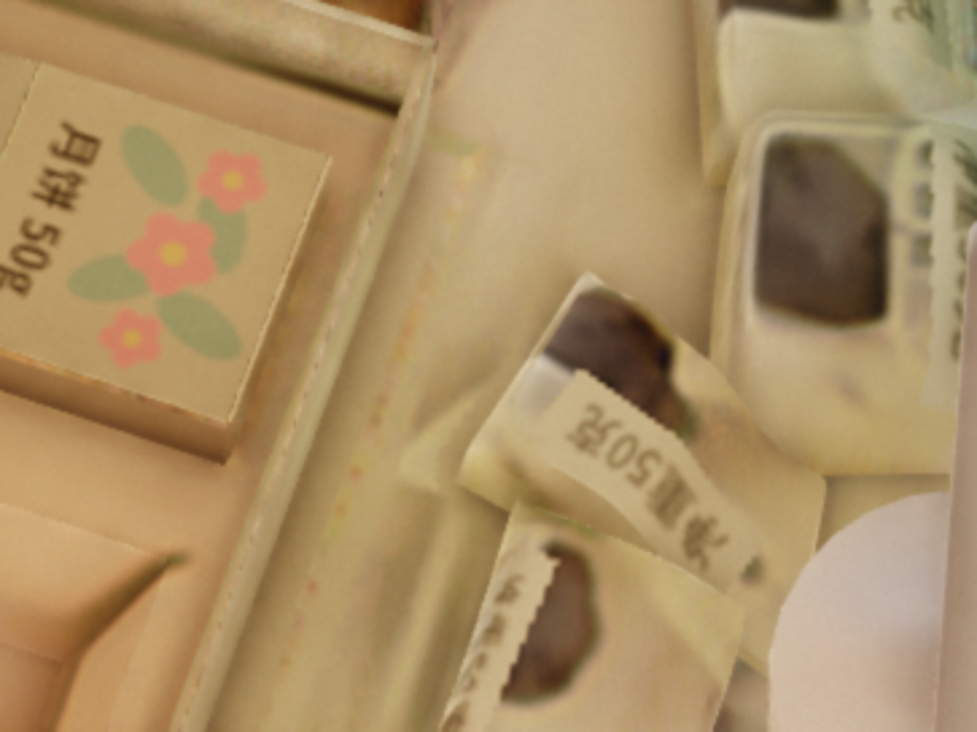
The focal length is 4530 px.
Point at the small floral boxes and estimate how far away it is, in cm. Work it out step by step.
Location: (173, 257)
Edges: (78, 417), (181, 108)
Span in pixels = √((181 - 78)² + (417 - 108)²) = 326 px
Actual span ≈ 9.2 cm
Distance from the camera = focal length × actual span / span in pixels = 4530 × 9.2 / 326 = 127.8 cm
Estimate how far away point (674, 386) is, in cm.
126.7
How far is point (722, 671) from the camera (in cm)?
125.9
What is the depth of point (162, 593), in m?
1.24
